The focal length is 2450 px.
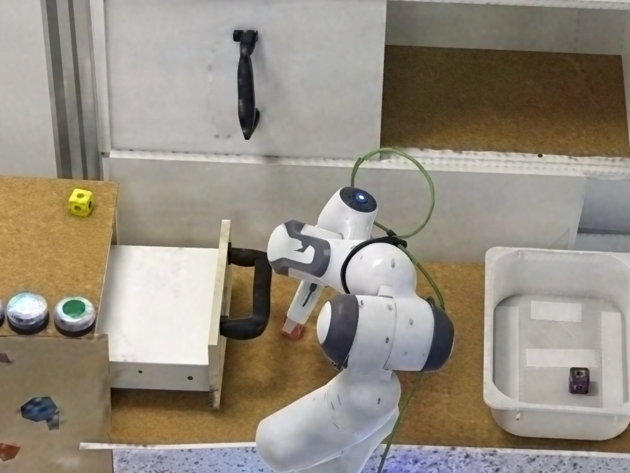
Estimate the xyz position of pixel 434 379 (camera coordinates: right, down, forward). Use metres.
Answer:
(0.217, 0.259, 4.444)

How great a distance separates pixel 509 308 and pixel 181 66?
2.510 feet

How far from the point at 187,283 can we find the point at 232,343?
0.15 metres

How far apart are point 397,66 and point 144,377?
0.84 metres

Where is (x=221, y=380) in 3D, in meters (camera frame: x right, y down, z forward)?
(-0.168, 0.257, 4.386)

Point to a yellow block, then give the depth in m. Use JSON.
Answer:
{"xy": [78, 207], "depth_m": 4.411}

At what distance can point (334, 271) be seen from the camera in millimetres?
4013

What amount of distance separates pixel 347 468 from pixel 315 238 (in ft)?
1.33

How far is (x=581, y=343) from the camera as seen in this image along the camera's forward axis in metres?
4.51

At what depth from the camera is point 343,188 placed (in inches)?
167.74

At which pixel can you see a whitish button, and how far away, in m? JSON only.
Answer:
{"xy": [18, 316], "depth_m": 4.173}

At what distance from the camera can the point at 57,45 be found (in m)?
4.32

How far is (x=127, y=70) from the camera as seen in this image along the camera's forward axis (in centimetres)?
440.3

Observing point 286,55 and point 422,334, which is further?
point 286,55

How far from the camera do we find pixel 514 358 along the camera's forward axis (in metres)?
4.48

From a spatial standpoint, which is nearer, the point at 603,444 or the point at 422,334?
the point at 422,334

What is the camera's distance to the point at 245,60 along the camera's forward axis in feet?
14.11

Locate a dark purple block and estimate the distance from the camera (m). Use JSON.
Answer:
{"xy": [579, 381], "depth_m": 4.391}

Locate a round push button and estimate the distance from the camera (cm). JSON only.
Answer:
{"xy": [63, 326], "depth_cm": 417.7}

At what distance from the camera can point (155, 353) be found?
432.2 centimetres

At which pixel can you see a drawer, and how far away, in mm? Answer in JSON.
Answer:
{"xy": [187, 315], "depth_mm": 4395}
